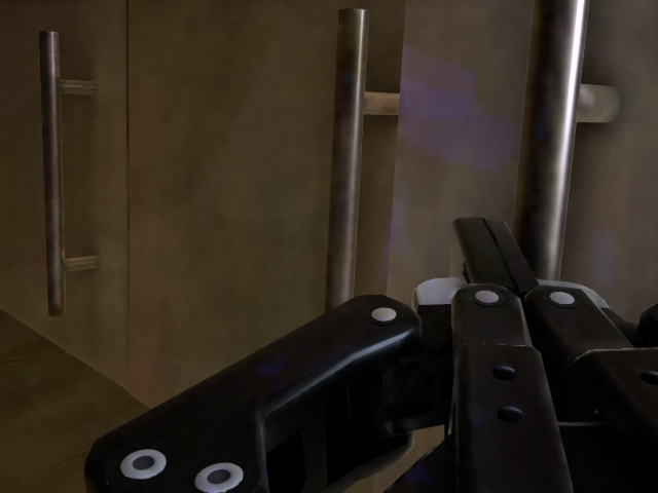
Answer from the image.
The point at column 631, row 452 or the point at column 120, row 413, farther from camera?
point at column 120, row 413

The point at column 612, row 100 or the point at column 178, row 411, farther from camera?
point at column 612, row 100

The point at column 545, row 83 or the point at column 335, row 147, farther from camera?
point at column 335, row 147

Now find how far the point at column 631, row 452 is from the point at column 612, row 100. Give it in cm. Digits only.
11.1

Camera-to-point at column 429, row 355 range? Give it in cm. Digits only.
11.9

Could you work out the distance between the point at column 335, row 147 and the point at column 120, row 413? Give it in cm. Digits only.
79.3

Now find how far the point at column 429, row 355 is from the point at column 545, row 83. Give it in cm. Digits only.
7.4

